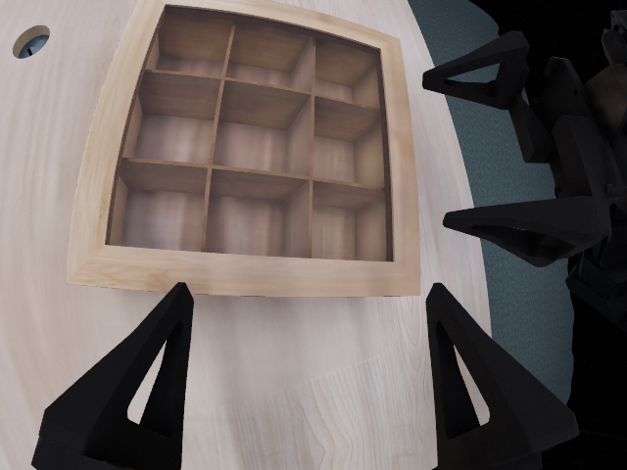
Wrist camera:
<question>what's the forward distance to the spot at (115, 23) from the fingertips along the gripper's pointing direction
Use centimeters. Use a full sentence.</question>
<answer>For the fingertips to be even with the spot at (115, 23), the arm must advance 26.5 centimetres.</answer>
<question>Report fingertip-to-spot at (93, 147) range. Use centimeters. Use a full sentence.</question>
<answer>From the end effector fingertips to the spot at (93, 147) it is 15.3 centimetres.</answer>
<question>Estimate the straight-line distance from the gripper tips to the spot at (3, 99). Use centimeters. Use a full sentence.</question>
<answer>Measured at the fingertips, my distance to the spot at (3, 99) is 35.8 centimetres.</answer>
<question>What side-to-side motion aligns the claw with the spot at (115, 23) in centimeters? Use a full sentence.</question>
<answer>The off-center distance of the spot at (115, 23) from the gripper centerline is 21.3 centimetres left.</answer>
